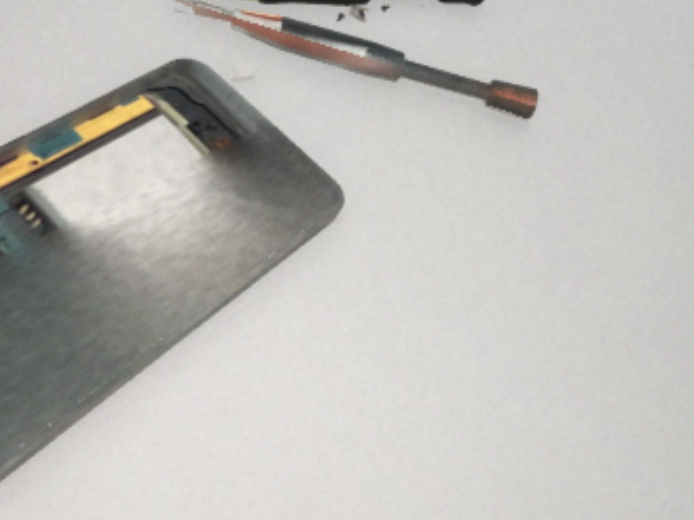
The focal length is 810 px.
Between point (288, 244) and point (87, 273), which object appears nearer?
point (87, 273)

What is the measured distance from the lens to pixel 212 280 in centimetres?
23.2

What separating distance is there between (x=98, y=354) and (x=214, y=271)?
0.143 feet

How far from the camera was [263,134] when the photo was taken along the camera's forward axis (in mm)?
271

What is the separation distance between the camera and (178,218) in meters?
0.240

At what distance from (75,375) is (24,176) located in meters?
0.064

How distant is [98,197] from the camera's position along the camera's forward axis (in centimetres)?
23.4

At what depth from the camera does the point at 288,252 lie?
24.7 centimetres

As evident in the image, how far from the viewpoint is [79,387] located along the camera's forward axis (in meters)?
0.200

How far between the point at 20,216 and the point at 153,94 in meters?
0.066

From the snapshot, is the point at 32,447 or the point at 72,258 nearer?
the point at 32,447

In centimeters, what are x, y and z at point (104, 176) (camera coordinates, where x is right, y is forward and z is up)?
(-7.2, 23.9, 2.5)

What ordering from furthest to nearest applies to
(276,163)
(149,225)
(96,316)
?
(276,163) → (149,225) → (96,316)

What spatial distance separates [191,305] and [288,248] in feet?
0.121

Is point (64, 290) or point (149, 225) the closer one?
point (64, 290)

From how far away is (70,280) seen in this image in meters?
0.216

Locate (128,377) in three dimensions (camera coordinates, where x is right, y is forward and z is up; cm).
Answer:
(-5.7, 20.5, -3.0)

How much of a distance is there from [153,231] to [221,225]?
0.069 feet

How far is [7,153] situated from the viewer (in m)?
0.229

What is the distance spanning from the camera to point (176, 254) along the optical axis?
0.763ft

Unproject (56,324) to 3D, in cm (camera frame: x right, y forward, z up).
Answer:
(-7.7, 20.7, -1.7)

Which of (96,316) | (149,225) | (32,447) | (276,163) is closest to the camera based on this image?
(32,447)

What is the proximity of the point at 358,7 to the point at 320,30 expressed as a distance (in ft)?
0.125
